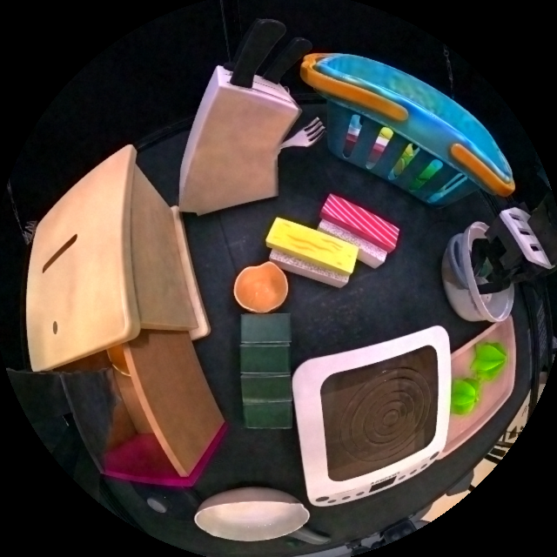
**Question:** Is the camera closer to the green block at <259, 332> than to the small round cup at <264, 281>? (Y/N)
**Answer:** Y.

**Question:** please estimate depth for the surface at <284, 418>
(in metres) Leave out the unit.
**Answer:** 0.120

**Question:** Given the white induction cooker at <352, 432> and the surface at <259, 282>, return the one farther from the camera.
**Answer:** surface at <259, 282>

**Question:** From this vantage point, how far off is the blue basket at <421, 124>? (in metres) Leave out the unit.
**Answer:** 0.099

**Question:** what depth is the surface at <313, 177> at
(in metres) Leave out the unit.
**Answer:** 0.216

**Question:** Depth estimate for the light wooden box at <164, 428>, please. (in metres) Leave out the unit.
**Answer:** 0.070

